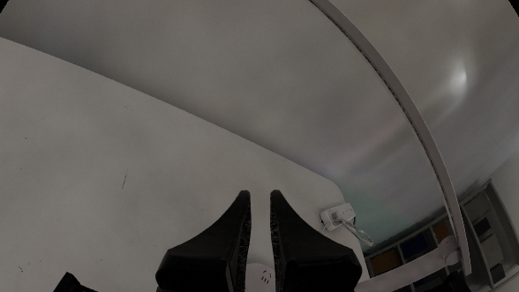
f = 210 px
| range to the point at <243, 102> from gripper tips (centimetres) | 44.6 |
| the point at <218, 41> distance (gripper tips) (centimetres) | 40.8 |
| the point at <178, 163> lateral position vs fingertips (centimetres; count right as positive) | -16.3 |
| tool tip to the point at <178, 163> along axis (centimetres) | 25.4 |
